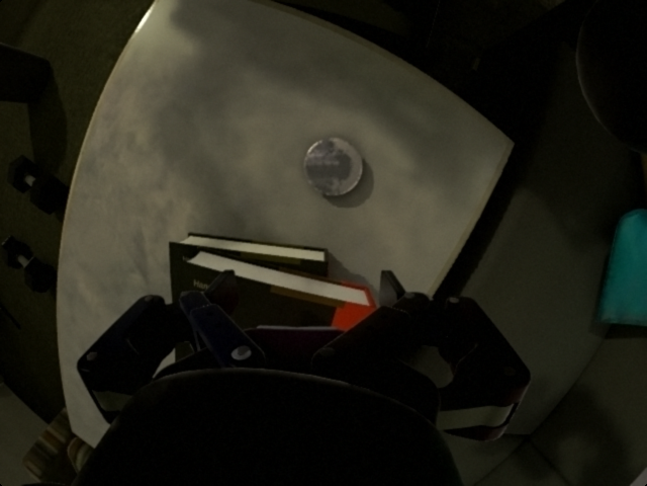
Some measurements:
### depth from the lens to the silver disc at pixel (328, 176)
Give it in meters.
0.291

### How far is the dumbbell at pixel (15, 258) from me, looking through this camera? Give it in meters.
0.676

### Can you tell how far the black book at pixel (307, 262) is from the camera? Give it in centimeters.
24.0

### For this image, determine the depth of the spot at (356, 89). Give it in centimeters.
28.3

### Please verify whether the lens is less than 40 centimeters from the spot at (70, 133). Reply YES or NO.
NO

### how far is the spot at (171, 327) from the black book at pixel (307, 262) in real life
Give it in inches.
5.7

